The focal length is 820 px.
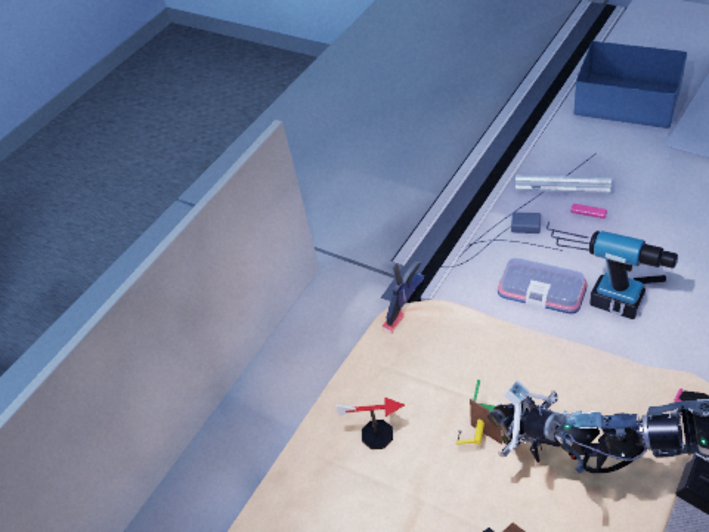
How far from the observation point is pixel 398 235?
2042 millimetres

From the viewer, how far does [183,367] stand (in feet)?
5.305

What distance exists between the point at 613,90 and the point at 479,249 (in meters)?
0.600

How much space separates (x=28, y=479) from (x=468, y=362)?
886mm

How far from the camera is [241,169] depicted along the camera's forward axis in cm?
159.2

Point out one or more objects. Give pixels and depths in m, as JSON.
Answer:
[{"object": "drill", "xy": [606, 297], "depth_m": 1.766}, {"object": "parts box", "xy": [625, 68], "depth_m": 2.318}, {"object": "storage case", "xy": [547, 291], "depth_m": 1.807}, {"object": "weather vane", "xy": [377, 438], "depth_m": 1.654}, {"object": "profile", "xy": [557, 183], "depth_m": 2.045}, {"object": "toy windmill annex", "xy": [479, 414], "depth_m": 1.599}]

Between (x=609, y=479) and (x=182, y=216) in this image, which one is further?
(x=182, y=216)

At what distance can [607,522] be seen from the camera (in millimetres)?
1478

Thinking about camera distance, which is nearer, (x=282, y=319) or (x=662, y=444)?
(x=662, y=444)

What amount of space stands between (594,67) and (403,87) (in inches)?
21.89

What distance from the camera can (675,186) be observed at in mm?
2024

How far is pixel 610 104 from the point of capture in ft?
7.185

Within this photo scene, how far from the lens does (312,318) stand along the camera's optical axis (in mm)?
1900

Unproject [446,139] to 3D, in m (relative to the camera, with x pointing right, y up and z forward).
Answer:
(0.255, 0.349, 2.266)

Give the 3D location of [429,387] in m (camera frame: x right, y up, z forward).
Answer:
(0.157, -0.257, 1.727)

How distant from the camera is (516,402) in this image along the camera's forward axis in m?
1.435

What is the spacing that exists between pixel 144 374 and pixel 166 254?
22.8 centimetres

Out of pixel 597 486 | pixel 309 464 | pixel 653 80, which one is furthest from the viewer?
pixel 653 80
